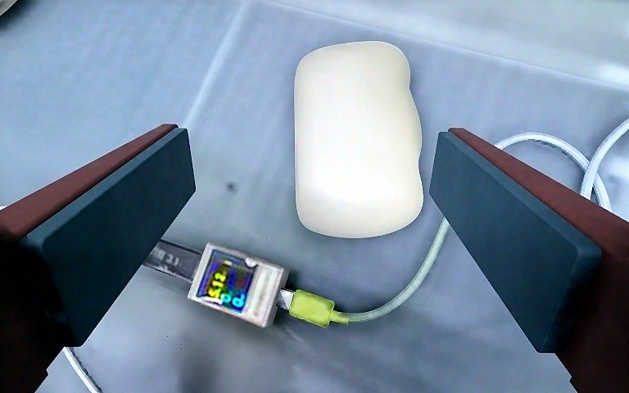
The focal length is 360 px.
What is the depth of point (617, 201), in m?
0.15
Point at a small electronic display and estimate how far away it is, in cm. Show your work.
Pixel: (251, 288)
Opposite edges: (203, 305), (223, 246)
Size in the image = √((223 − 203)² + (305 − 246)²) = 62 px
Physical size ≈ 2.7 cm
Distance from the camera = focal length × physical size / size in the image = 360 × 2.7 / 62 = 15.7 cm
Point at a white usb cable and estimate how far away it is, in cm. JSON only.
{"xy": [303, 309], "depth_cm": 15.2}
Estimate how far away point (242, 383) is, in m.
0.16
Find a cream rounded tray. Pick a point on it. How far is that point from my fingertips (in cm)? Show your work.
Where the fingertips would meet: pixel (312, 151), depth ≈ 11.2 cm
Cream rounded tray: pixel (341, 194), depth ≈ 15.1 cm
Ahead = object depth − fingertip depth = 15.1 − 11.2 = 3.9 cm
Right of the fingertips ≈ 1.2 cm
Down from the fingertips ≈ 1.3 cm
Straight-line distance = √(ahead² + right² + down²) = √(3.9² + 1.2² + 1.3²) = 4.3 cm
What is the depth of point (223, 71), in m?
0.19
